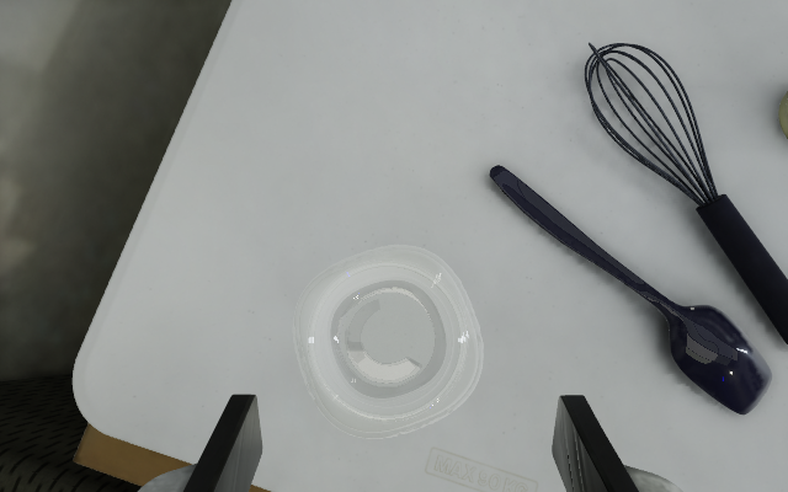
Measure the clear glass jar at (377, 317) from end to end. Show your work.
Real size ≈ 7.9 cm
Endpoints: (354, 254), (420, 428)
Size in pixels = √((420 − 354)² + (428 − 254)²) = 186 px
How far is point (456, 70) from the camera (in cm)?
38.4
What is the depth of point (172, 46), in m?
0.665
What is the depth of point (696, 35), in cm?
39.2
